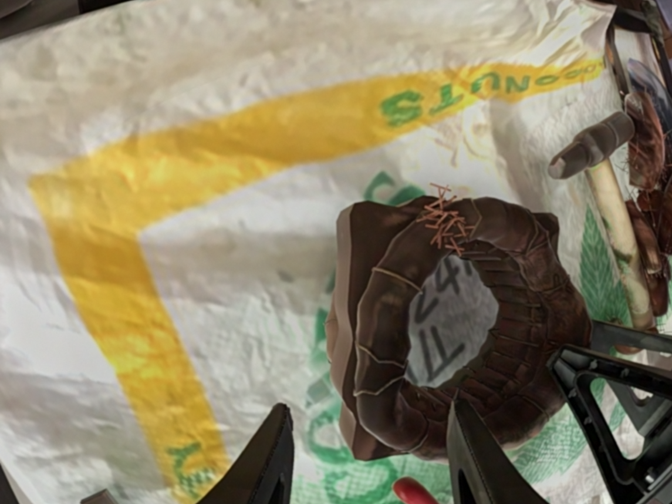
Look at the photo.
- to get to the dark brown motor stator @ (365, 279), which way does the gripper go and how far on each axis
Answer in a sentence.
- I can touch the dark brown motor stator @ (365, 279) with my fingertips by moving 0.1 in left, 0.3 in up and 2.2 in forward.
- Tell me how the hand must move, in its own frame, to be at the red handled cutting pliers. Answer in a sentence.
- Getting the fingertips onto the red handled cutting pliers requires moving 1.0 in right, 4.3 in down and 0.5 in forward.
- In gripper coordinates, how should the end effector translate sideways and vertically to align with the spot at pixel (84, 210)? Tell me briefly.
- Go 5.0 in left and 1.5 in up.
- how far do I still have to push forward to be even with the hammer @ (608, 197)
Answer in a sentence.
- The hammer lies ahead of the gripper tips, along the gripper axis, by 6.4 in.
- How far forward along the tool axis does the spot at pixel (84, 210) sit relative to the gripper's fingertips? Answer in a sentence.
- Measured along the approach axis, the fingertips are short of the spot at pixel (84, 210) by 2.4 in.
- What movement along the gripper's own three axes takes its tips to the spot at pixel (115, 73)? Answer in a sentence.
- To touch the spot at pixel (115, 73), the robot must shift its gripper 3.9 in left, 3.6 in up and 2.8 in forward.
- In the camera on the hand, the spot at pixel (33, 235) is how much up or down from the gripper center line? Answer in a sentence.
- The up/down move of the end effector in its own frame that lines it up with the spot at pixel (33, 235) is 1.3 in up.
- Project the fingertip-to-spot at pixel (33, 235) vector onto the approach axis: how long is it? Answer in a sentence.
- Along where the gripper points, the separation between its tips and the spot at pixel (33, 235) is 1.9 in.
